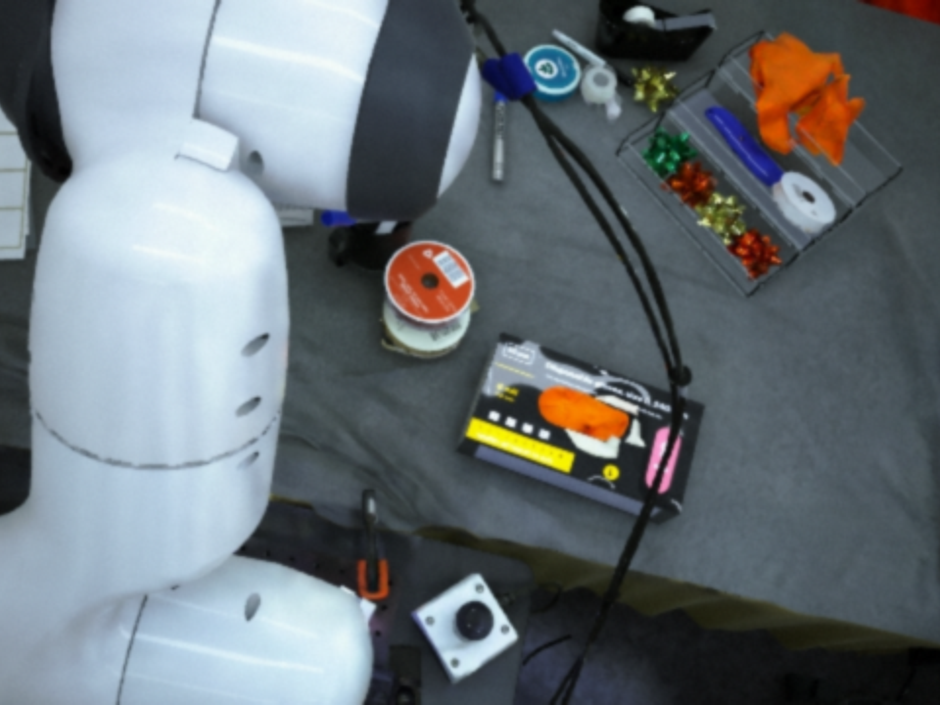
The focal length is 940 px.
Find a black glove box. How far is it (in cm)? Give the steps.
Pixel: (613, 435)
Edge pixels: (546, 485), (590, 364)
Apparent size = sqrt((590 - 546)**2 + (485 - 364)**2) = 129 px
Real size ~ 14.2 cm
Distance from the camera = focal length * real size / apparent size = 940 * 14.2 / 129 = 103.5 cm
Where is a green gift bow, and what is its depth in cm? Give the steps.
Pixel: (662, 155)
Edge pixels: (648, 164), (687, 133)
Apparent size = sqrt((687 - 648)**2 + (164 - 133)**2) = 50 px
Real size ~ 6.1 cm
Distance from the camera = focal length * real size / apparent size = 940 * 6.1 / 50 = 114.7 cm
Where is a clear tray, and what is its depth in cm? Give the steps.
Pixel: (692, 114)
Edge pixels: (689, 85), (826, 236)
Apparent size = sqrt((826 - 689)**2 + (236 - 85)**2) = 204 px
Real size ~ 26.3 cm
Distance from the camera = focal length * real size / apparent size = 940 * 26.3 / 204 = 121.2 cm
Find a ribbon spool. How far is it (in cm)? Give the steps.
Pixel: (445, 279)
Edge pixels: (428, 241), (428, 332)
Apparent size = 332 - 241 = 91 px
Real size ~ 10.3 cm
Distance from the camera = focal length * real size / apparent size = 940 * 10.3 / 91 = 106.4 cm
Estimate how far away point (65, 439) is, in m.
0.385
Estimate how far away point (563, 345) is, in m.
1.102
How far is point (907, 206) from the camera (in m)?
1.267
